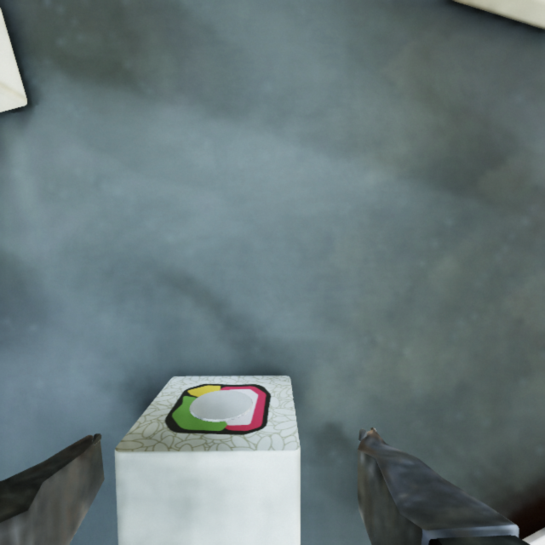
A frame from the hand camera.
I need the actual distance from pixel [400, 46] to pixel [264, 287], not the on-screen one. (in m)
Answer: ~0.083 m
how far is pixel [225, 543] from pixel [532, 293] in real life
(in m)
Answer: ~0.108 m
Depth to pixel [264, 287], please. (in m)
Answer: ~0.097 m
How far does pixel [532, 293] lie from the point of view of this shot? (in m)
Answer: ~0.097 m
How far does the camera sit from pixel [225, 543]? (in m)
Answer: ~0.062 m
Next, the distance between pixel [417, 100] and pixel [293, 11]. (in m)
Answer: ~0.045 m
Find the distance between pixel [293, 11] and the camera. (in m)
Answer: ~0.092 m
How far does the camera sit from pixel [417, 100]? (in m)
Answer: ~0.093 m
